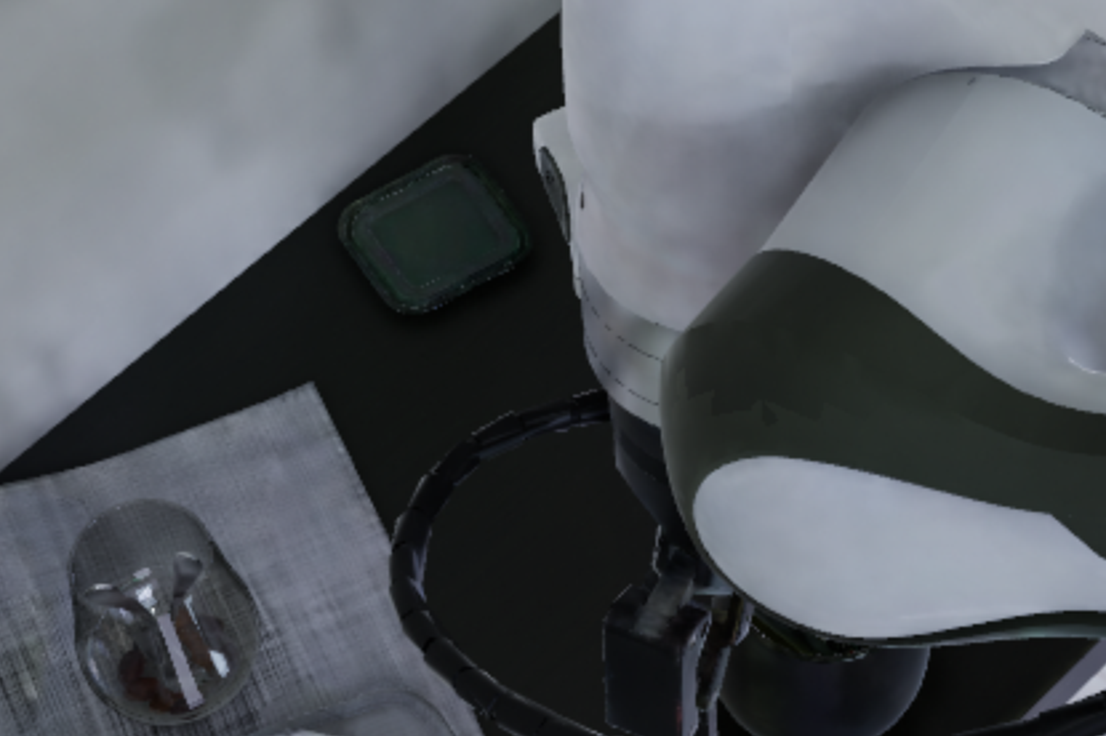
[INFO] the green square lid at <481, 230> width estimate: 0.09 m
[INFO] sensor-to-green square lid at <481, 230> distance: 1.38 m
